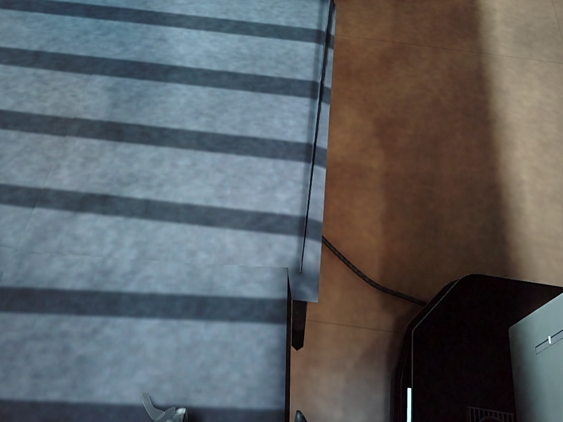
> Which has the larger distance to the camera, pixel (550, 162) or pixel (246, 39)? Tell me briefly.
Pixel (550, 162).
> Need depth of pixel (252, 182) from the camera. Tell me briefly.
Somewhere near 13.9 cm.
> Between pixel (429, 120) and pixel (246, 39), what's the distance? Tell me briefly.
Somewhere around 107.1 cm.
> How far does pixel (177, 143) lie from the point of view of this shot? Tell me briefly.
Looks like 14.5 cm.
